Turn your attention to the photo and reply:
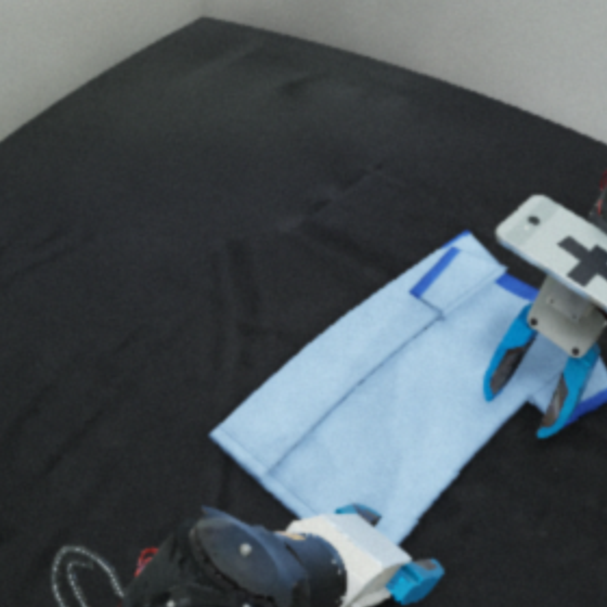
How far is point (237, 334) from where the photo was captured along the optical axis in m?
0.70

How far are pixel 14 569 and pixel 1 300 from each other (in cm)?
39.1

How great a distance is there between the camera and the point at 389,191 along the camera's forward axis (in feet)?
2.78

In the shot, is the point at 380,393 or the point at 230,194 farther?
the point at 230,194

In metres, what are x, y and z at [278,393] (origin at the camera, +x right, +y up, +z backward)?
(-0.027, -0.097, -0.634)

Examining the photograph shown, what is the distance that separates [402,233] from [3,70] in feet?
2.72

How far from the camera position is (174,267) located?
0.78 meters

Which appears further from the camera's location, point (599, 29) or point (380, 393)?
point (599, 29)

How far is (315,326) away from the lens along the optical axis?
700 millimetres

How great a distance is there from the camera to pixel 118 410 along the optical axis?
0.65 metres

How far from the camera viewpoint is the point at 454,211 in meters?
0.82

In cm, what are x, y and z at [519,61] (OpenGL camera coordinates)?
(36.3, 43.3, -93.2)

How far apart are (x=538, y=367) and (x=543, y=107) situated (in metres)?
0.56

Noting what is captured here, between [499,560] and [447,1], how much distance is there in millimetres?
904

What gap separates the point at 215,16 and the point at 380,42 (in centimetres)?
46.8

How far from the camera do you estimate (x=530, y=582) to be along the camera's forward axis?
19.04 inches

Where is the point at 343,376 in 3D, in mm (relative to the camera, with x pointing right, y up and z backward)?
(44, -79, -641)

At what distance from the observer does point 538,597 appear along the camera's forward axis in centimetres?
47.3

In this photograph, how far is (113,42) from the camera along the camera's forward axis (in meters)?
1.18

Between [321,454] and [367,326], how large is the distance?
6.63 inches
